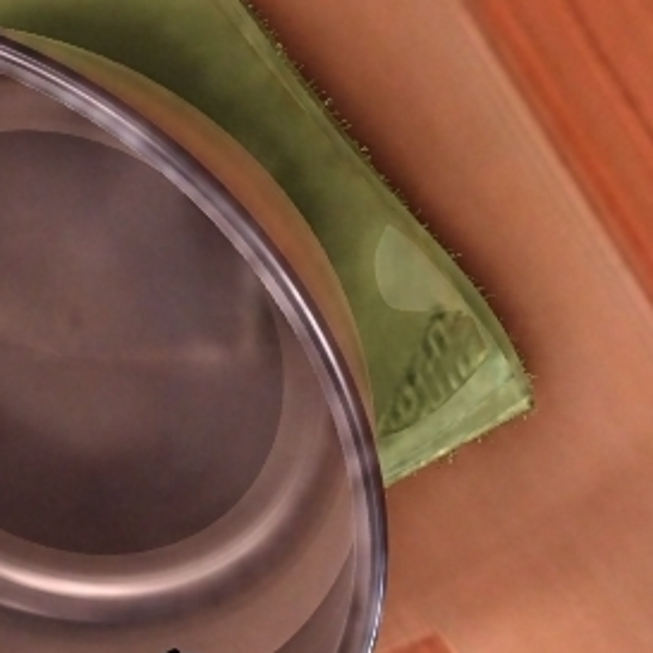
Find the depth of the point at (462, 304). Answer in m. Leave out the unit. 0.175
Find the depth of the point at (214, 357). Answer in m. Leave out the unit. 0.187
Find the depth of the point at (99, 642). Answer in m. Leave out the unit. 0.203
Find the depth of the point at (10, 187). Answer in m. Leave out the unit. 0.185
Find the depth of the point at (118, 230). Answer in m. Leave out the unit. 0.183
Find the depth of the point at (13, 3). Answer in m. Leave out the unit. 0.174
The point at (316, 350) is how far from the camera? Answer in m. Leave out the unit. 0.130
